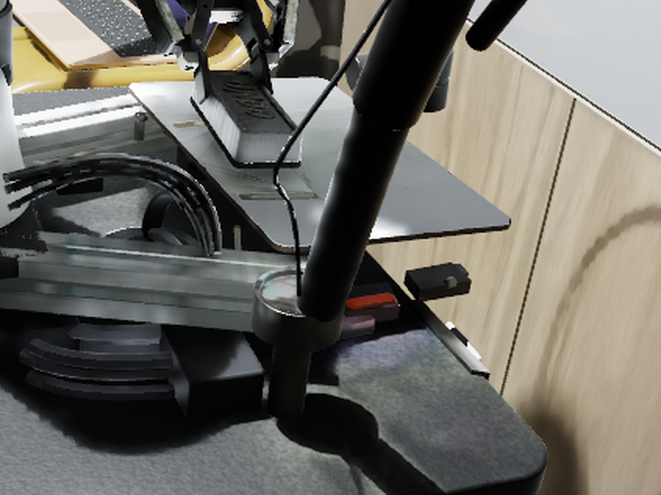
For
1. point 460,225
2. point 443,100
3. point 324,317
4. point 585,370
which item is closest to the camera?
point 443,100

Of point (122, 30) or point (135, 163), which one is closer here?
point (135, 163)

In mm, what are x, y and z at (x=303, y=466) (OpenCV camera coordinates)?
(-16, 132, 675)

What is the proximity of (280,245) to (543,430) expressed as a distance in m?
0.688

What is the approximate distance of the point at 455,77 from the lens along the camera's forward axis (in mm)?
1433

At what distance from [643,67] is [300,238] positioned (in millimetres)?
506

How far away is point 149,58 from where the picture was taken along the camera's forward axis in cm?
161.6

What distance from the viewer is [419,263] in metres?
1.573

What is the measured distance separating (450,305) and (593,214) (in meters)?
0.340

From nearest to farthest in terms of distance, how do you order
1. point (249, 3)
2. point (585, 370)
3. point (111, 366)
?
1. point (111, 366)
2. point (249, 3)
3. point (585, 370)

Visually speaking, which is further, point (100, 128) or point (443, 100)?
point (100, 128)

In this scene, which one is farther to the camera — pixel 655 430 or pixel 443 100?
pixel 655 430

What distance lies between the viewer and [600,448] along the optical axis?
1234 mm

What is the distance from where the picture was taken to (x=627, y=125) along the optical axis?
1137 mm

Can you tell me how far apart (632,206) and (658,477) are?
0.893 feet

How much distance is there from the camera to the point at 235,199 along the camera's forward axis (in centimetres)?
79.2

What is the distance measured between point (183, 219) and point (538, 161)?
0.518m

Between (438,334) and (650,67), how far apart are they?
43.5 centimetres

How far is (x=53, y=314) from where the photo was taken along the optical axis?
0.727m

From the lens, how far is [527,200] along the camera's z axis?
131.4 centimetres

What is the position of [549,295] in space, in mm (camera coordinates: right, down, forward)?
(248, 55, 1293)

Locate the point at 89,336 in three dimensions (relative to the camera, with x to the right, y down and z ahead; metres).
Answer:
(-0.157, 0.058, 0.720)

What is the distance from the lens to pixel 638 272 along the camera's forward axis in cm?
114.7
